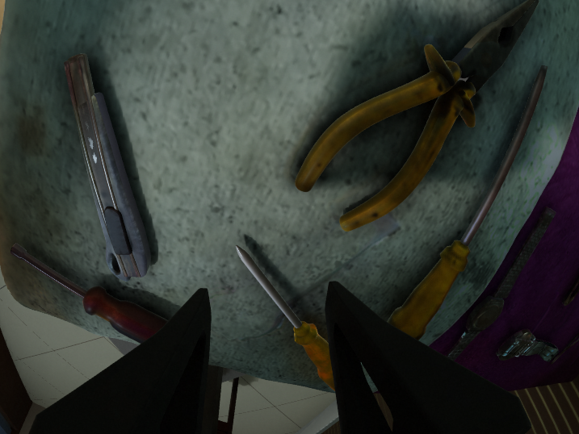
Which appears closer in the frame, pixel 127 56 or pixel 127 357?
pixel 127 357

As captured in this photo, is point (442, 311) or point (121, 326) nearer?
point (121, 326)

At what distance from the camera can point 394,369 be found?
57 millimetres

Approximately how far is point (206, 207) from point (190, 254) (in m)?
0.032

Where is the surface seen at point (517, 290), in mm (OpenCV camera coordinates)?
(195, 61, 222)

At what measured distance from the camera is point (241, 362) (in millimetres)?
224

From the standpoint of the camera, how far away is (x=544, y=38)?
122mm

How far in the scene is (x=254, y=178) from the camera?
15.2 centimetres

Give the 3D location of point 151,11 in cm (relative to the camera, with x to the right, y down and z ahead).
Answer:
(-5.6, -8.8, 10.8)

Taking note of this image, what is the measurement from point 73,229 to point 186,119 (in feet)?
0.316

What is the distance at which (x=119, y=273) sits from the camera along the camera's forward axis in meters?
0.163

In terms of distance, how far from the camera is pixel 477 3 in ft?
0.376

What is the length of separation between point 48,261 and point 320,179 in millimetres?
177

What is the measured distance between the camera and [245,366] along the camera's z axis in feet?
0.749

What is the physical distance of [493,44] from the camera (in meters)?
0.113

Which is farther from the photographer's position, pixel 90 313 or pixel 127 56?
pixel 90 313

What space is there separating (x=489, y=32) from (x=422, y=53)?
0.036 metres
